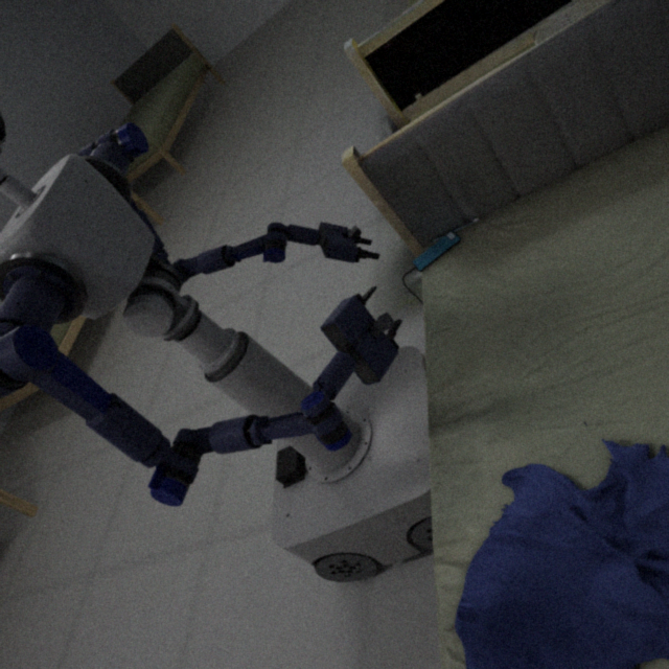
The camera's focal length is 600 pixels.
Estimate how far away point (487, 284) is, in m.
1.59
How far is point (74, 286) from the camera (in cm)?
114.2
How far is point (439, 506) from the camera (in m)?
1.27
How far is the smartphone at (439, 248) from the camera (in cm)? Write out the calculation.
Physical size: about 15.7 cm
Edge pixels: (416, 267), (457, 234)
Size in the image = sqrt((457 - 416)^2 + (267 - 234)^2) = 53 px
Depth = focal length * physical size / size in the image = 600 * 15.7 / 53 = 177.7 cm
